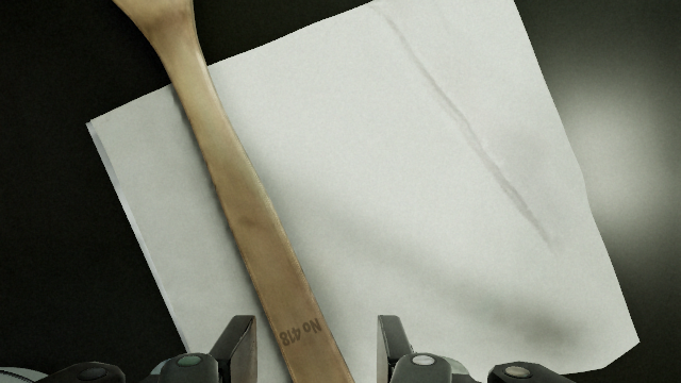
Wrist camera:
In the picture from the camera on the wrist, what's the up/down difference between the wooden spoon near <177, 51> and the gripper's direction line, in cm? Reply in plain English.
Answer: In the tool frame, the up-or-down offset from the tool line to the wooden spoon near <177, 51> is 9.6 centimeters up.
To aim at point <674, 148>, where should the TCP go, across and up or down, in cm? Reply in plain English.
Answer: To aim the arm at point <674, 148>, jog it 13.7 centimeters to the right and 6.1 centimeters up.
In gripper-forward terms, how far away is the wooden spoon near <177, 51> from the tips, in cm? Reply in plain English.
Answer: Looking down the gripper's axis, the fingertips are behind the wooden spoon near <177, 51> by 4.0 centimeters.
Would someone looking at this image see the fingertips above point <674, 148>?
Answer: No.
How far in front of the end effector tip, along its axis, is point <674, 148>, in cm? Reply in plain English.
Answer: Only counting the approach direction, point <674, 148> is forward of the fingertip plane by 5.2 centimeters.
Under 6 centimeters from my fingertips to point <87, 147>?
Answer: No
